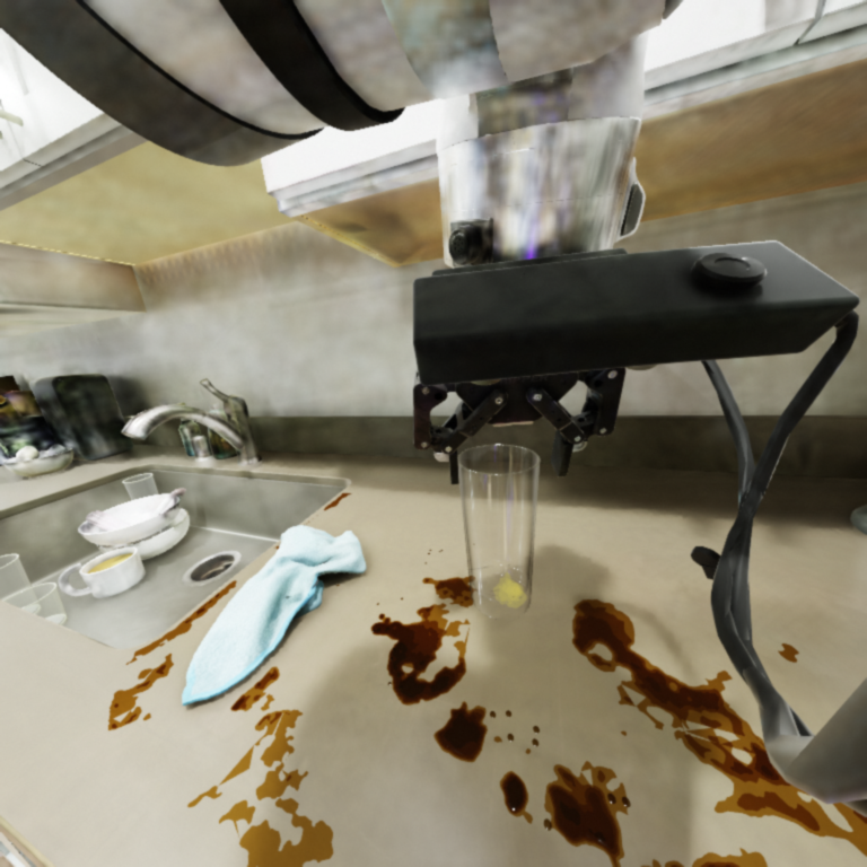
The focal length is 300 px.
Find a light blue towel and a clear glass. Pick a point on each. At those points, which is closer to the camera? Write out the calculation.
Light blue towel: pixel (285, 587), depth: about 31.8 cm
Clear glass: pixel (500, 506), depth: about 24.9 cm
Depths: 24.9 < 31.8
Closer: clear glass
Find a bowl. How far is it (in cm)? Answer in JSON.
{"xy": [141, 506], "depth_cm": 80.5}
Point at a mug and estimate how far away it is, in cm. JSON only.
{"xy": [108, 583], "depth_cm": 62.3}
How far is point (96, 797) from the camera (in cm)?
19.4
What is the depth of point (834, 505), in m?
0.42
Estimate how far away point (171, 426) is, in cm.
100.8
